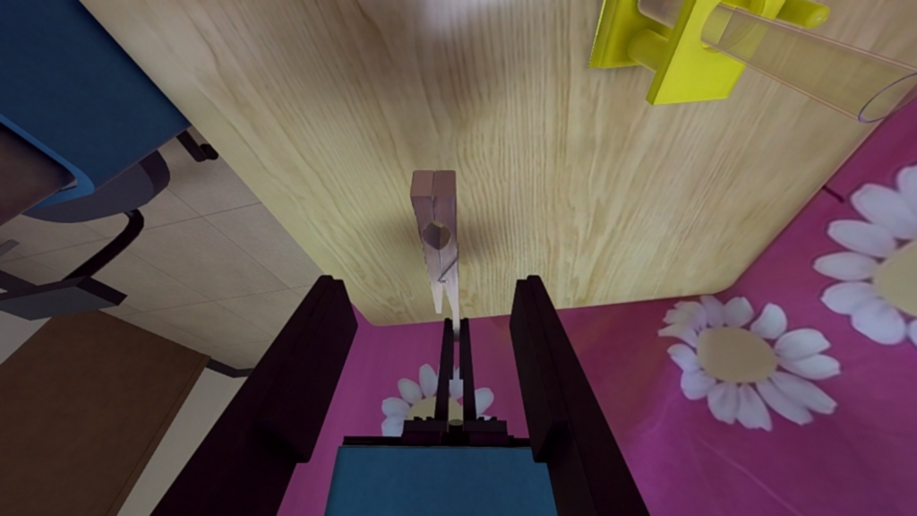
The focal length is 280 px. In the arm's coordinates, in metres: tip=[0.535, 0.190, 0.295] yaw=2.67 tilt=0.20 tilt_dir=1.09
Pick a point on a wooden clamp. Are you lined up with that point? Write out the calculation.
Wooden clamp: at (439, 203)
Spot straight below the gripper: (448, 88)
Error right in the image ≈ 0.002 m
Error up in the image ≈ 0.017 m (as if seen from straight overhead; perspective puts the point's pixel below the landing spot)
Image right, in the arm's axes = (cos(yaw), sin(yaw)) = (cos(2.67), sin(2.67)) = (-0.891, 0.454)
Image up, in the arm's axes = (-sin(yaw), cos(yaw)) = (-0.454, -0.891)
Move = error right × image right + error up × image up = 0.002 × (-0.891, 0.454) + 0.017 × (-0.454, -0.891) = (-0.010, -0.014) m
Target = tip + move = (0.535, 0.190) + (-0.010, -0.014) = (0.525, 0.176) m
Length of the move = √((-0.010)² + (-0.014)²) = 0.017 m
Lined up (within 0.02 m)? 0.017 < 0.02, so yes
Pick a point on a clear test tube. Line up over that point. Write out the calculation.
Clear test tube: at (811, 66)
Spot straight below the gripper: (448, 88)
Error right in the image ≈ 0.130 m
Error up in the image ≈ 0.049 m
Image right, in the arm's axes = (cos(yaw), sin(yaw)) = (cos(2.67), sin(2.67)) = (-0.891, 0.454)
Image up, in the arm's axes = (-sin(yaw), cos(yaw)) = (-0.454, -0.891)
Move = error right × image right + error up × image up = 0.130 × (-0.891, 0.454) + 0.049 × (-0.454, -0.891) = (-0.138, 0.015) m
Target = tip + move = (0.535, 0.190) + (-0.138, 0.015) = (0.397, 0.205) m
Length of the move = √((-0.138)² + 0.015²) = 0.139 m
Lined up already (within 0.02 m)? 0.139 ≥ 0.02, so no
